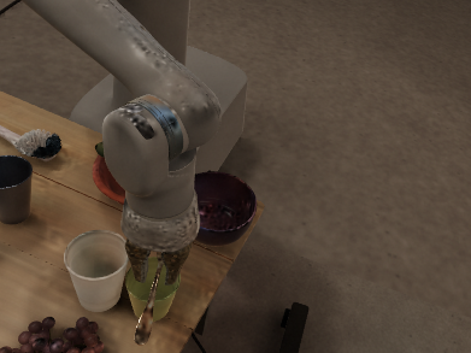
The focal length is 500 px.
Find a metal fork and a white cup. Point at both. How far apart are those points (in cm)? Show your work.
Metal fork: at (145, 323), depth ≈ 68.9 cm
White cup: at (95, 281), depth ≈ 68.9 cm
Gap across the image ≈ 8.9 cm
Depth gap = 68.9 - 68.9 = 0.0 cm
Distance = sqrt(gap across the image^2 + depth gap^2) = sqrt(8.9^2 + 0.0^2) = 8.9 cm
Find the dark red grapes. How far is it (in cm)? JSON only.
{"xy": [86, 329], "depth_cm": 71.1}
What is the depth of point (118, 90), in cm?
122.8
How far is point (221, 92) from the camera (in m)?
1.500
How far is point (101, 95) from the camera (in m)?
1.350
